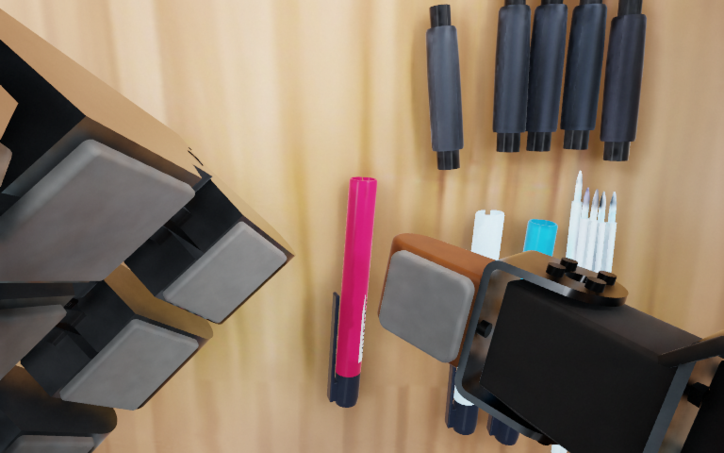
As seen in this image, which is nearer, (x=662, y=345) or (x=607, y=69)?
(x=662, y=345)

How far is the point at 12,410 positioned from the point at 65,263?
0.061m

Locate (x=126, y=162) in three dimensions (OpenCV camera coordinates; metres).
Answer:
(-0.035, -0.009, 0.069)

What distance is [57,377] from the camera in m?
0.114

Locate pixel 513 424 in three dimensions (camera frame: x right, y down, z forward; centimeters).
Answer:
(3.5, 4.5, 10.7)

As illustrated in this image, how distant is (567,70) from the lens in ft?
0.467

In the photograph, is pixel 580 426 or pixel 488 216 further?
pixel 488 216

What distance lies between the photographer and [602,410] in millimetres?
90

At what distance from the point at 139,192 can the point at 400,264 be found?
0.066 metres

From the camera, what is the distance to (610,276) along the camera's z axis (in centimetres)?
10.2

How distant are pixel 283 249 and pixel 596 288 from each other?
0.077 m

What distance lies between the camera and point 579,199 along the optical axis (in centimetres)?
15.5

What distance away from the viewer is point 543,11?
0.137 meters

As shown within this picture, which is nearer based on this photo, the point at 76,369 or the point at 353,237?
the point at 76,369

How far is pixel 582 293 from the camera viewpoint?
0.095 m

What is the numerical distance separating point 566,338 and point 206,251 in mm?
83

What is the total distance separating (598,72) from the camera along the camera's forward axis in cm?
13.9
